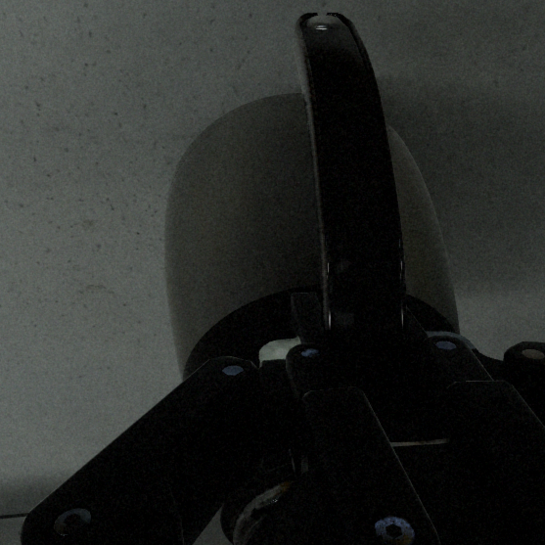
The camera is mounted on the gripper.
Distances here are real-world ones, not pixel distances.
| distance between point (343,42) and point (385,497) | 14.5 cm. |
| point (468,55) to point (178,458) dist | 30.9 cm. |
| depth difference (point (343,42) farther than point (455,504)) | 9.1 cm. |
| farther item, point (364,356) vs point (178,458) | Point (364,356). |
| point (225,175) camera depth | 23.7 cm. |
| point (468,55) range from camera | 32.2 cm. |
| distance camera to point (385,497) | 7.6 cm. |
